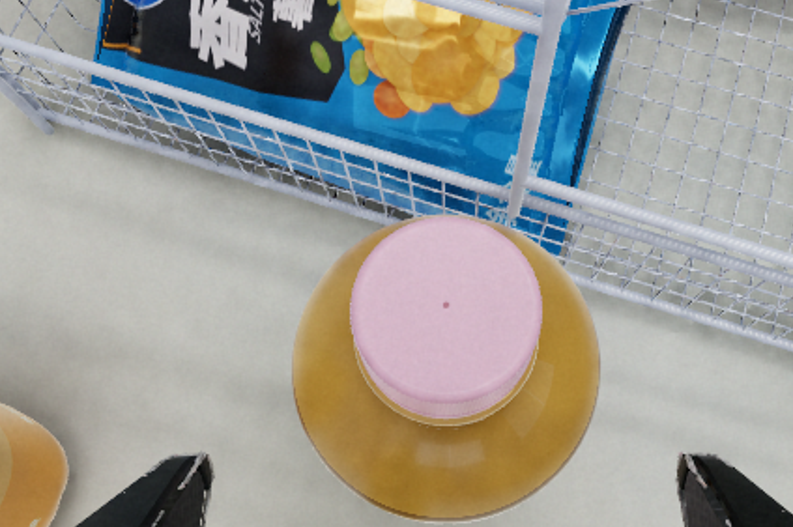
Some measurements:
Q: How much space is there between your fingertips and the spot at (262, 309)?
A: 20.4 cm
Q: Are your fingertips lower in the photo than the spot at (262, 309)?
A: yes
